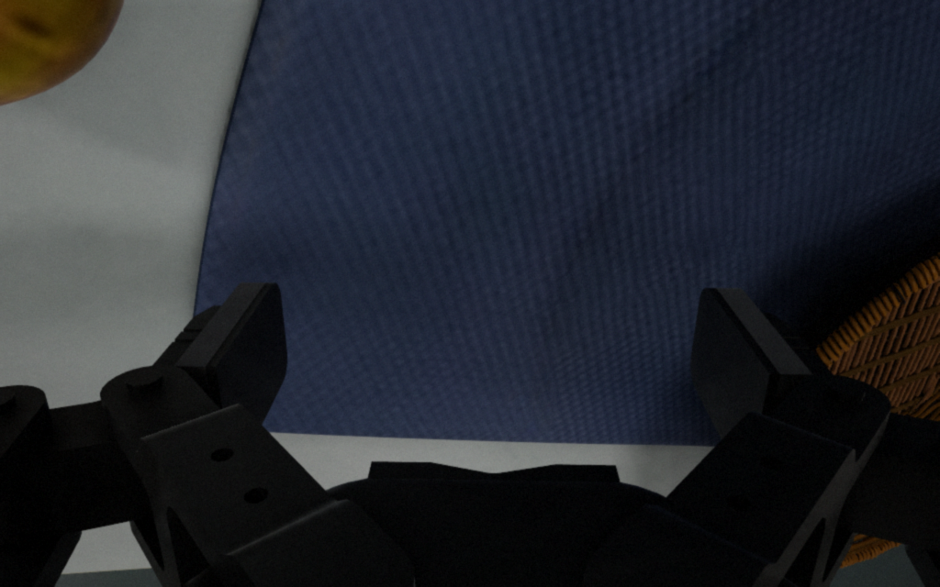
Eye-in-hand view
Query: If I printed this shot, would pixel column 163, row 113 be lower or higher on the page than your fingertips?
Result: Higher.
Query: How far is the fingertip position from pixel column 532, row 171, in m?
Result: 0.111 m.
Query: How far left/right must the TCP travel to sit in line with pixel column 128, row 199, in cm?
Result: Left by 10.8 cm.
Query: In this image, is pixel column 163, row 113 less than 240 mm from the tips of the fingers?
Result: Yes.
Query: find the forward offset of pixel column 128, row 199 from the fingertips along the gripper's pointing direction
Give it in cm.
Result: 6.8 cm.
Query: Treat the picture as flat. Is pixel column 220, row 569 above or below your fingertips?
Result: Below.
